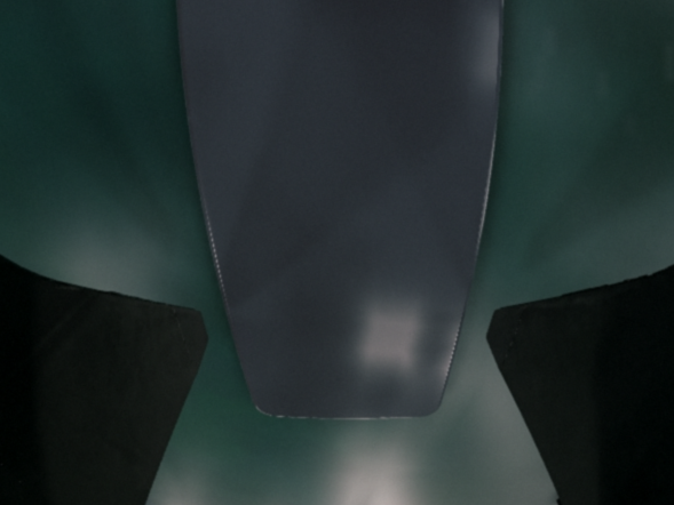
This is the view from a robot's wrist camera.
(1) I need to know: is the spot at pixel (612, 429) nearer the camera than the spot at pixel (554, 334) is?
Solution: Yes
(2) The spot at pixel (439, 130) and the spot at pixel (377, 337): which is further from the camera?
Solution: spot at pixel (377, 337)
(3) What's the distance from my viewpoint to the spot at pixel (275, 392) (meters)? Just the number.
Solution: 0.132
(4) Tell me the distance between the camera and the spot at pixel (260, 351). Use meters. Just the number.
Solution: 0.120
(5) What's the straight distance from the spot at pixel (275, 392) over to the spot at pixel (554, 334) (meters)? Just the number.
Solution: 0.102
(6) Checking: how far is the spot at pixel (29, 182) from my camera right now (meters)? Just the number.
Solution: 0.095
